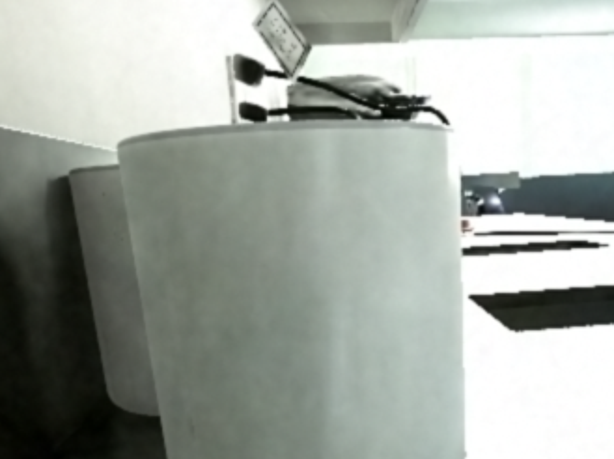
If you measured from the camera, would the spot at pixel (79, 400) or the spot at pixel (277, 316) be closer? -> The spot at pixel (277, 316) is nearer the lens.
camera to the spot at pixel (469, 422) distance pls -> Roughly 8.8 inches from the viewpoint.
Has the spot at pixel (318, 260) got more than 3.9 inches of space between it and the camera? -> yep
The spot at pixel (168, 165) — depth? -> Maybe 5.9 inches.
